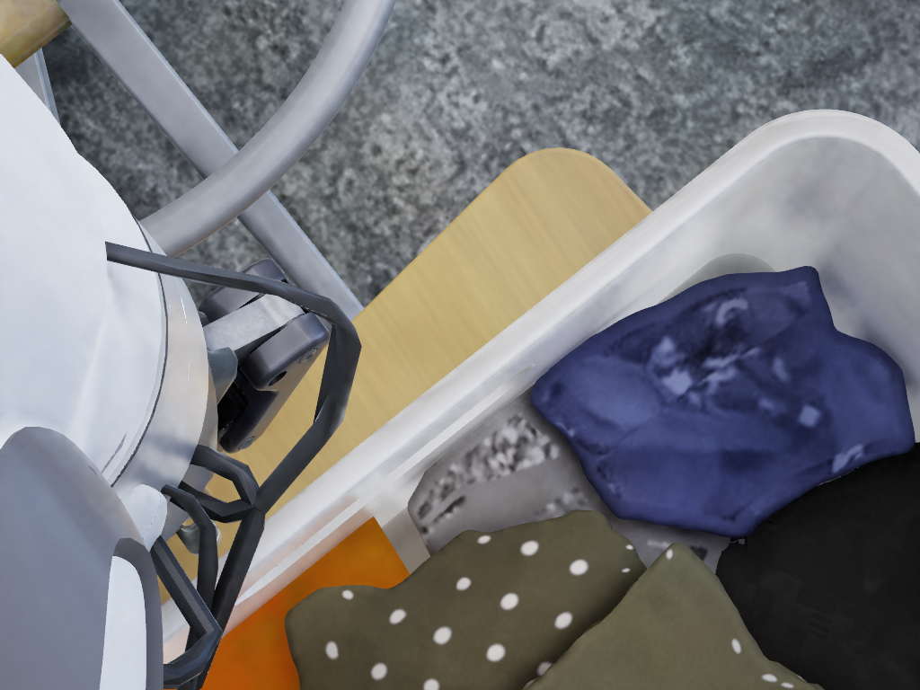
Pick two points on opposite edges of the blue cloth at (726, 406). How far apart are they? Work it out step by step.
True span ≈ 6.6 cm
Edge pixels: (670, 298), (780, 509)
Apparent span = √((780 - 670)² + (509 - 298)²) = 238 px
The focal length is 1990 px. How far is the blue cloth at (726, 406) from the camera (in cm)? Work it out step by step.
Depth = focal length · true span / apparent span = 1990 · 6.6 / 238 = 55.2 cm
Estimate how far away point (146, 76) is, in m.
1.186
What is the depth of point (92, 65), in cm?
134.2
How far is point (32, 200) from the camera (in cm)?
28.7
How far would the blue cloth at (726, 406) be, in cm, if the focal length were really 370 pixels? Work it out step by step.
Depth = focal length · true span / apparent span = 370 · 6.6 / 238 = 10.3 cm
